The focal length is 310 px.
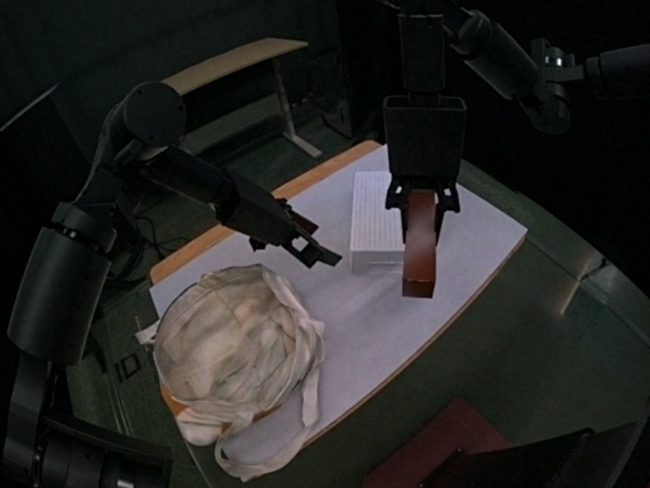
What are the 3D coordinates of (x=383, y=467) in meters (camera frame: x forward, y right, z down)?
(0.843, 0.196, 0.744)

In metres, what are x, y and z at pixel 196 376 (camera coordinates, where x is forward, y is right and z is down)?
(0.501, -0.234, 0.242)

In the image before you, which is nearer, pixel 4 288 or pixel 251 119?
pixel 4 288

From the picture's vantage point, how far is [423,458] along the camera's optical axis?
83.9cm

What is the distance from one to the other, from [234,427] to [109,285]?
4.791 ft

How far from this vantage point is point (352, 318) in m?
0.571

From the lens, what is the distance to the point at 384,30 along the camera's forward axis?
1441mm

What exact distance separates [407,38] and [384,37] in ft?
5.143

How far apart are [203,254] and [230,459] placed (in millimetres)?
479

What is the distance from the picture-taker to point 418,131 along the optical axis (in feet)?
1.092

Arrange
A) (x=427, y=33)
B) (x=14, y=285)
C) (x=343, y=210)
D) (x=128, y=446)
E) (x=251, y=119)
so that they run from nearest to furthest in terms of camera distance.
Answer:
(x=128, y=446) → (x=427, y=33) → (x=343, y=210) → (x=14, y=285) → (x=251, y=119)

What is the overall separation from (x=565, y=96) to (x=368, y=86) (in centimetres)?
179.8

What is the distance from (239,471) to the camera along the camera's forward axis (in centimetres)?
39.9

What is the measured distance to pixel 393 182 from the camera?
40.0 cm

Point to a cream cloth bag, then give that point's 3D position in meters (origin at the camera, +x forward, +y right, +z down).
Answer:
(243, 330), at (0.574, -0.158, 0.168)

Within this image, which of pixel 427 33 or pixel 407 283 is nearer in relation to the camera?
pixel 427 33

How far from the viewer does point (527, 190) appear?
154.7cm

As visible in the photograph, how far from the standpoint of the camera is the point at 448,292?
0.575m
